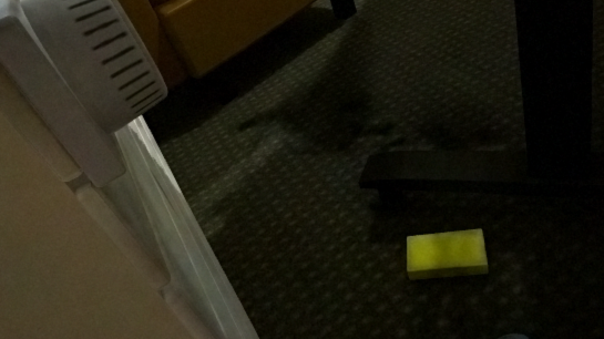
physical length of the yellow sponge:
113 mm
true width of the yellow sponge:
69 mm
the yellow sponge depth from viewpoint:
750 mm
